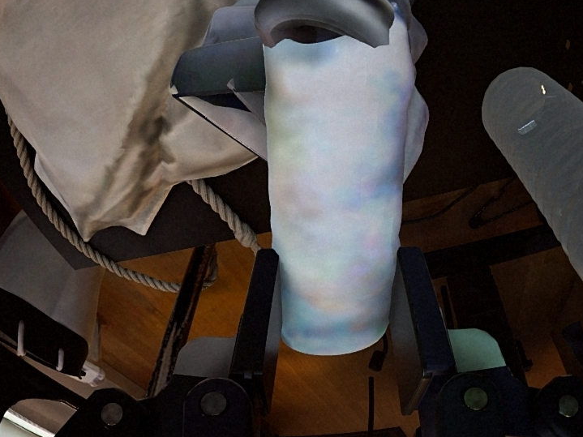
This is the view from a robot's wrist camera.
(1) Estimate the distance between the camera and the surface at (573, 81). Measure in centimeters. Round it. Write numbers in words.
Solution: nineteen centimetres
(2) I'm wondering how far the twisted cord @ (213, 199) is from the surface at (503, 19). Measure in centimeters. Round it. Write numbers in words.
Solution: twenty-five centimetres
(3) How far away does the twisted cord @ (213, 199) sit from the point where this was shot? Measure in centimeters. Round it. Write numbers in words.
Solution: twenty-eight centimetres
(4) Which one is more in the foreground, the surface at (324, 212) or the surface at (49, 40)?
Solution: the surface at (324, 212)
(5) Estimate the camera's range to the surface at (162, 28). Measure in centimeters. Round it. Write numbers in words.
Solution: fifteen centimetres
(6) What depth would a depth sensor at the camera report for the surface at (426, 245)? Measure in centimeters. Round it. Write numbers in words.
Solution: ninety-four centimetres
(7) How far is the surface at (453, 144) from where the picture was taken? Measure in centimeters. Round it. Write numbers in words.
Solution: twenty-four centimetres
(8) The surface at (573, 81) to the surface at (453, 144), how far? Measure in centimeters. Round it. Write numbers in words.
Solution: eleven centimetres
